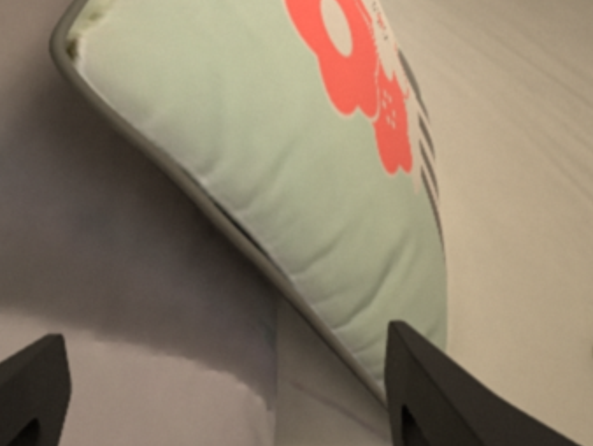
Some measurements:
How much space is there between your fingertips and the cushion located at (242,106)? Tell me briefly.
Something like 148 mm.
Align with the spot at pixel (195,118): left or right? Tell me briefly.
The spot at pixel (195,118)? left.
Would moving the gripper 220 mm in its pointing direction leave it still before the spot at pixel (195,118)?
No
